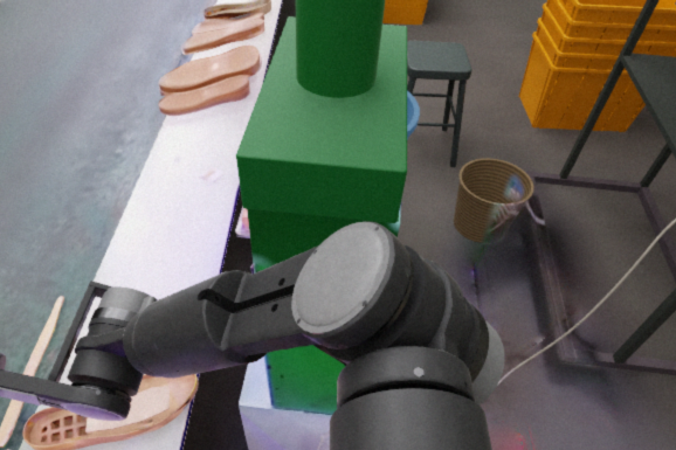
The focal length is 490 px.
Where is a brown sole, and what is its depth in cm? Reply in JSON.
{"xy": [181, 75], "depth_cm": 141.9}
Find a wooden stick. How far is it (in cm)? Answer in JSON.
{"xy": [30, 371], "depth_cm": 88.6}
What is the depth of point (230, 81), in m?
1.428
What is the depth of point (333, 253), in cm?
34.4
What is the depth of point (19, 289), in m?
1.011
